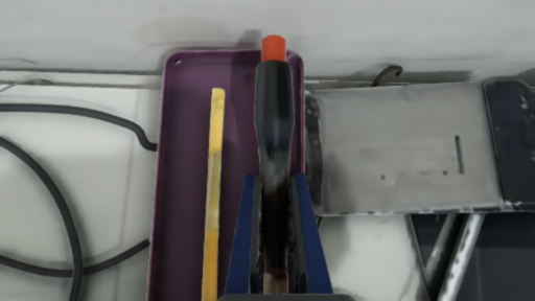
Is the yellow pry stick on the left or right of the gripper as seen in the photo? Tell me briefly.
Left, no doubt.
Looking at the image, how far left or right of the fingertips is the black cables at column 28, row 159 (centimetres)? Tell me briefly.
13.2 cm left, approximately.
I need the approach-axis distance from the fingertips to the black cables at column 28, row 159. (in centimetres) Tell me briefly.
4.8 cm in the pointing direction.
